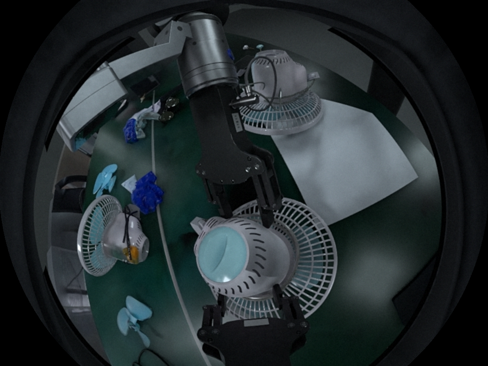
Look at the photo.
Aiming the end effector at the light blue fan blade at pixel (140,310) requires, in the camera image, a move down.
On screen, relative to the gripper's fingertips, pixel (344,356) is lower.
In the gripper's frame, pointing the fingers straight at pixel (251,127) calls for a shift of 1 cm to the right and 23 cm up.
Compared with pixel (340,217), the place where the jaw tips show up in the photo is lower.
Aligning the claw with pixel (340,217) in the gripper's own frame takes 16 cm to the right and 6 cm up.
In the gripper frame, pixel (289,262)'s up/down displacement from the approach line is 2 cm up.
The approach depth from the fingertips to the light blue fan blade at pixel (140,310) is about 13 cm.
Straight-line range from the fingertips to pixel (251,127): 28 cm.
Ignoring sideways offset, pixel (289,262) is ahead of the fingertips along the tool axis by 3 cm.
